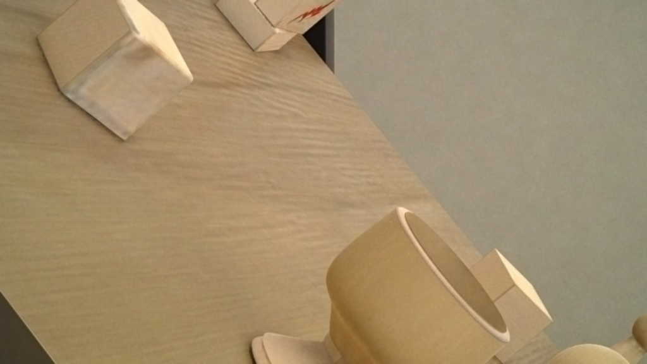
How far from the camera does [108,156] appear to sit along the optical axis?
1.806ft

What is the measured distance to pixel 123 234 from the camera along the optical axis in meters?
0.509

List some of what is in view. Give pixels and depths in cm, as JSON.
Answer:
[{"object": "wooden cube", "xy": [90, 47], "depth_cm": 55.8}]

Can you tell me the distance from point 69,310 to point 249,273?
160mm

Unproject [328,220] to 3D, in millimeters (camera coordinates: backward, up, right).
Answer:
(-748, -15, 2)

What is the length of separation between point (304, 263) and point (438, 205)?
0.364 m

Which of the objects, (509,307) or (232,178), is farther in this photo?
(509,307)

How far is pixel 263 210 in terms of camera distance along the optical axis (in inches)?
26.20

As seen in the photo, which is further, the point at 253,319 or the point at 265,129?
the point at 265,129

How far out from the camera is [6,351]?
406 mm

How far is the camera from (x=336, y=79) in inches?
40.69

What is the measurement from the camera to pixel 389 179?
0.942m

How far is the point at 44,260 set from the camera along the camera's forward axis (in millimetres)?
443

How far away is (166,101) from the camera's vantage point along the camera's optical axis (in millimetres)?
571

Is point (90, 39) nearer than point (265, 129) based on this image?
Yes

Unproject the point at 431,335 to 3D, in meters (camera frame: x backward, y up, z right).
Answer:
(-0.506, -0.040, 0.028)

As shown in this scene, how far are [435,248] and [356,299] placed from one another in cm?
4.5

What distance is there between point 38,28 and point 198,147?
0.086 meters
